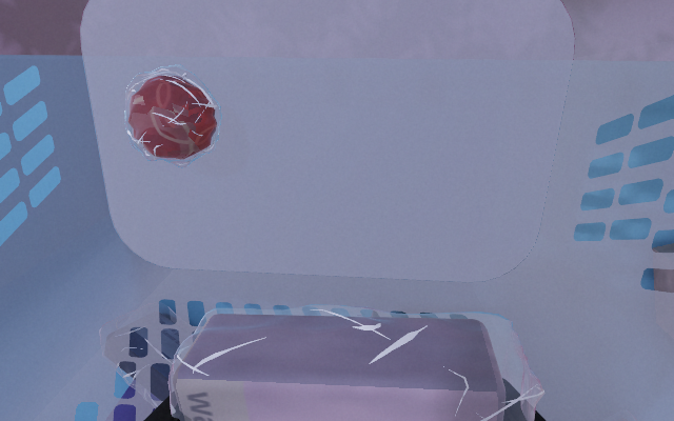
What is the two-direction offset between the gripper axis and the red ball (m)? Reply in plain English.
Go 0.074 meters left and 0.037 meters up.

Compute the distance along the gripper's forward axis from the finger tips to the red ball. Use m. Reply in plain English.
Around 0.105 meters to go.

